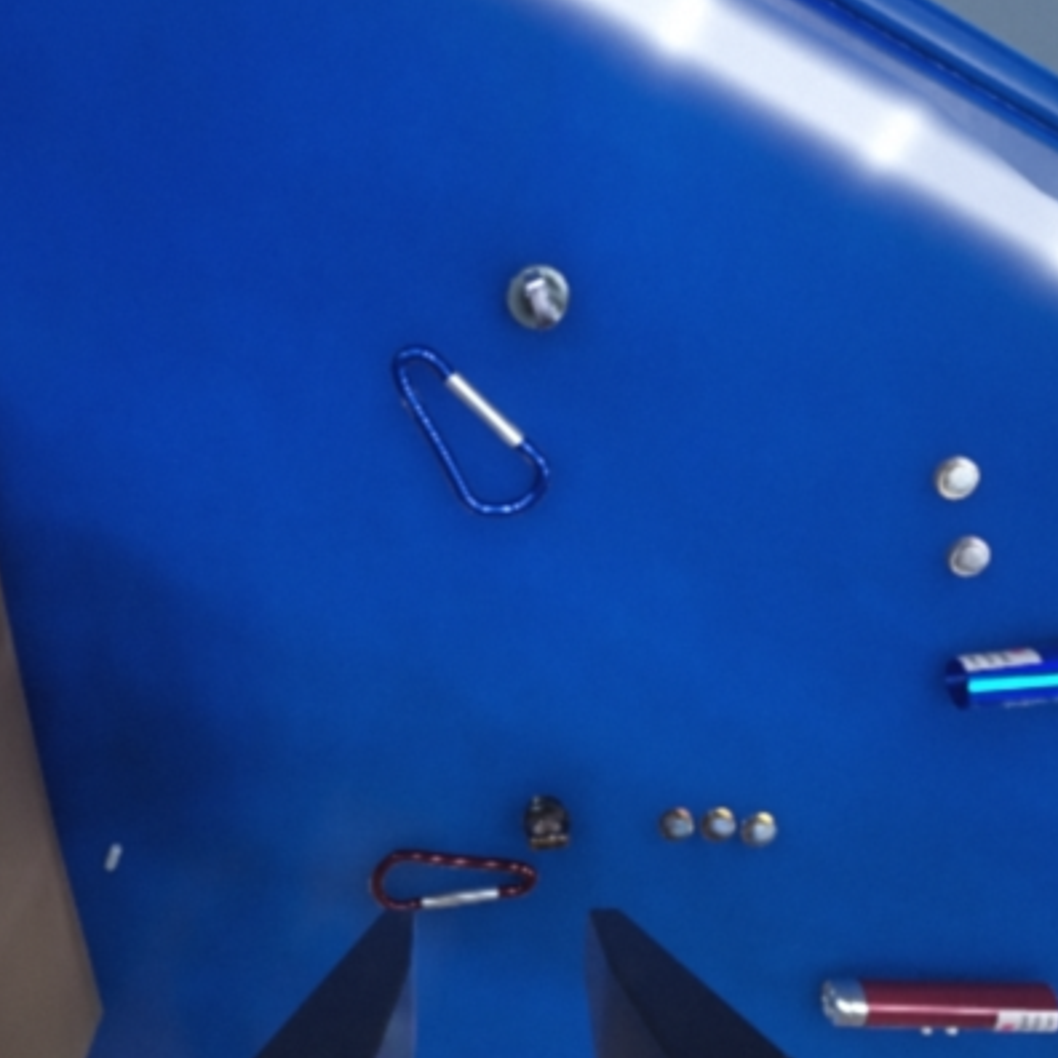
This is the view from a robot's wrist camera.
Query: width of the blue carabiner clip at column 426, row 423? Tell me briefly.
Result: It's about 17mm across.
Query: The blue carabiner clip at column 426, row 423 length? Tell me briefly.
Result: It comes to about 44mm.
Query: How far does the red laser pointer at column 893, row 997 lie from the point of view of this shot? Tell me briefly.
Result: About 269mm.
